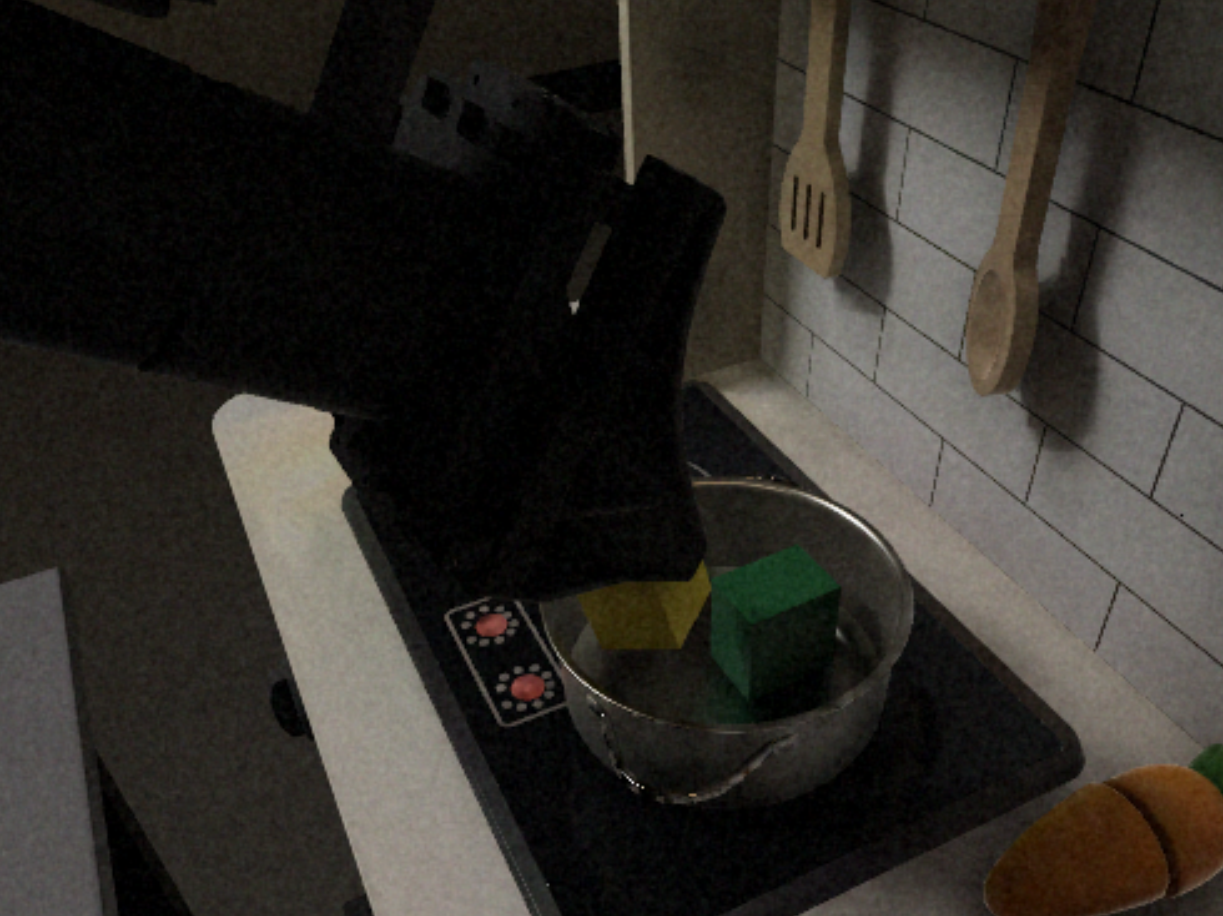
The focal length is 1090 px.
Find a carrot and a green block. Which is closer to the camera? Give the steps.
Carrot: pixel (1052, 884), depth ≈ 30.6 cm
Green block: pixel (777, 632), depth ≈ 36.9 cm
Comparison: 30.6 < 36.9
Answer: carrot
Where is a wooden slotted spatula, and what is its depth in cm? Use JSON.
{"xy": [812, 243], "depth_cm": 45.1}
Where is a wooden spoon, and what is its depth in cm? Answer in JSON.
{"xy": [999, 298], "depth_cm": 36.4}
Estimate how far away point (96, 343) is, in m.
0.192
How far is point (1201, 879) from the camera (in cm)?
31.1
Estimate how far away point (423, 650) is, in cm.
41.6
